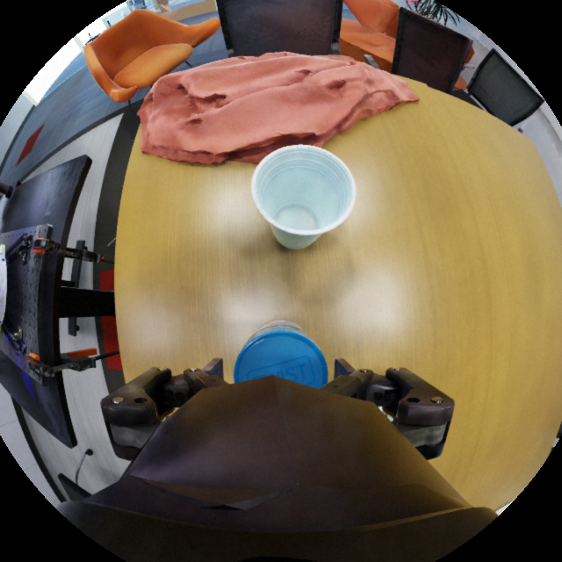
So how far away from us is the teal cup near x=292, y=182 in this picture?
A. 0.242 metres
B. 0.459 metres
A

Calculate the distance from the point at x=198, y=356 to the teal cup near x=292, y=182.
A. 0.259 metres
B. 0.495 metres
A

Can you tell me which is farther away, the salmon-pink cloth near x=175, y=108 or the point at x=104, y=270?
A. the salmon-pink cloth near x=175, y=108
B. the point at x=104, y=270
B

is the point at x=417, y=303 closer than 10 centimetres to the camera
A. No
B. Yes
A

